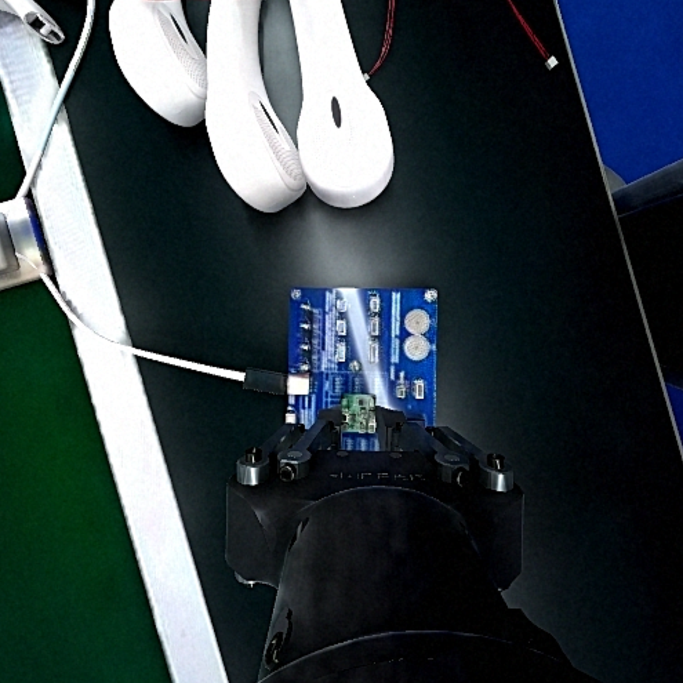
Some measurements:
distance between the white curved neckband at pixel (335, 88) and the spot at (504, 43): 13.5cm
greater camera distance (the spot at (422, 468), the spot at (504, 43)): the spot at (504, 43)
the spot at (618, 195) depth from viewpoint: 33.1cm
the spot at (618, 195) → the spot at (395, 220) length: 25.5cm
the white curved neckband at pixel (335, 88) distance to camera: 21.1cm
